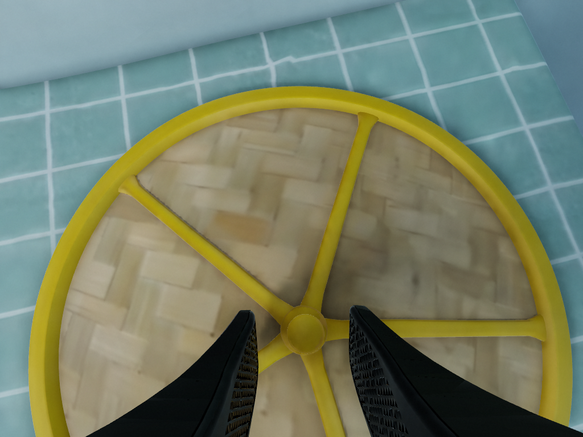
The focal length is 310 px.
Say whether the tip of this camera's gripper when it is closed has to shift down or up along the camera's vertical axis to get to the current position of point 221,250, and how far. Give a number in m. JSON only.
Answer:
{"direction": "up", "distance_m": 0.027}

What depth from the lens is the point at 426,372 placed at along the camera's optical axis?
68 mm

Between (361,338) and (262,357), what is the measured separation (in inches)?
1.83

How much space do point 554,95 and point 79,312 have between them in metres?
0.292

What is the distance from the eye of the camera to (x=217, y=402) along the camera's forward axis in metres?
0.062

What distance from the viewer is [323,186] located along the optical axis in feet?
0.484

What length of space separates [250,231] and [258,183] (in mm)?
25

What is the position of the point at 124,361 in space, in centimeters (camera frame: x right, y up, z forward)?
(-7.3, -6.3, 13.5)

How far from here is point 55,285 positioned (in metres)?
0.146

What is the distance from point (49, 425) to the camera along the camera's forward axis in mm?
134

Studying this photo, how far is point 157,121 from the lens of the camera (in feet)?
0.611

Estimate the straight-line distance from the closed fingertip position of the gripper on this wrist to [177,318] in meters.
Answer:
0.056

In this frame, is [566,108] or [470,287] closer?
[470,287]

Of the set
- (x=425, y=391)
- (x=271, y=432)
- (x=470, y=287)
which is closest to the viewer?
(x=425, y=391)

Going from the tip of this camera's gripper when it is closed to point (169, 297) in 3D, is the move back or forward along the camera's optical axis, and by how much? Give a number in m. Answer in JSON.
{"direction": "forward", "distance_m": 0.023}

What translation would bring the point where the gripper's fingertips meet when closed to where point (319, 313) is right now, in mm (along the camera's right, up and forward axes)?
(8, 3, 10)

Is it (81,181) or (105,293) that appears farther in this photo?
(81,181)

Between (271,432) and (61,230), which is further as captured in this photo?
(61,230)

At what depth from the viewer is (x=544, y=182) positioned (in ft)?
0.584

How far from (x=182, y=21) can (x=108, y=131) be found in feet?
0.257

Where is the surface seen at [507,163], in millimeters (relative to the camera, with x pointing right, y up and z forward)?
(127, 33, 181)

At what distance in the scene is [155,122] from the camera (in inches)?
7.32

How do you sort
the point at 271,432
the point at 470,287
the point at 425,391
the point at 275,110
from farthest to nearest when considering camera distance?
the point at 275,110 → the point at 470,287 → the point at 271,432 → the point at 425,391

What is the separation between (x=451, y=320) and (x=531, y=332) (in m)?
0.044

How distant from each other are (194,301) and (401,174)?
0.116 meters

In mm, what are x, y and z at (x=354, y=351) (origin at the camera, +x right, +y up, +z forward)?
(20, -43, 99)

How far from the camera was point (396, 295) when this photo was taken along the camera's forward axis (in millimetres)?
133
